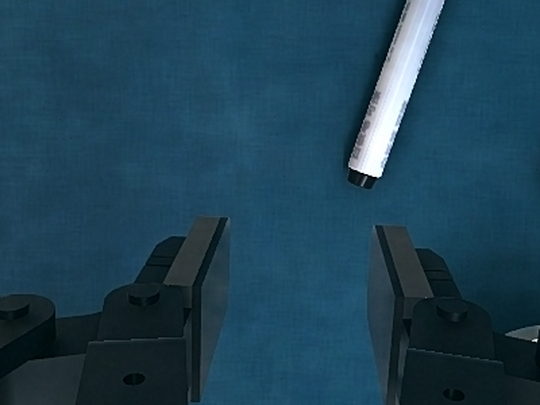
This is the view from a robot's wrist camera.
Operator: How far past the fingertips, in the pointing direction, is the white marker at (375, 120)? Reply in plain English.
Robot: About 190 mm along the axis.
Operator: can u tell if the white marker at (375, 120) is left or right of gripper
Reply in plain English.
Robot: Should be right.
